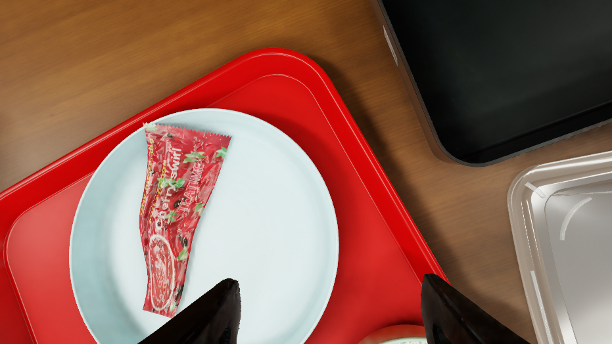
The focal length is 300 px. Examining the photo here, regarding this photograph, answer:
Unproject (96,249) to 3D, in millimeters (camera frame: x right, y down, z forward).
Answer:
(-149, 56, 241)

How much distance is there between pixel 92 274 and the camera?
236mm

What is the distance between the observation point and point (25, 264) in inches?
10.26

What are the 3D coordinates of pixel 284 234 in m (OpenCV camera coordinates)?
(-0.013, 0.044, 0.223)

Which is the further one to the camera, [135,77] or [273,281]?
[135,77]

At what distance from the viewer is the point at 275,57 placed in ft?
0.73

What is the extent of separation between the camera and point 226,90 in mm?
238

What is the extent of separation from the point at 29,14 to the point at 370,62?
0.30 meters

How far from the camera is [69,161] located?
0.802 ft

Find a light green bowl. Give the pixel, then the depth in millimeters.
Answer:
[397, 333], 177 millimeters

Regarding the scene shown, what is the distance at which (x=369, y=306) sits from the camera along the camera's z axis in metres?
0.21

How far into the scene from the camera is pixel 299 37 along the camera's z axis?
24.0cm

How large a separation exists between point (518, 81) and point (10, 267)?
0.41m

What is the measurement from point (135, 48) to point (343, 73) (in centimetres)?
17.6

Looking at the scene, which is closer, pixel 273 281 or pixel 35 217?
pixel 273 281

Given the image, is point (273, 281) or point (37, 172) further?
point (37, 172)

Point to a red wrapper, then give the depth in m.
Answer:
[179, 167], 0.229 m

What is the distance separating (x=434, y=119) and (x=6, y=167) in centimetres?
34.6

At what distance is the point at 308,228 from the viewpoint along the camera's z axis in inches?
8.68
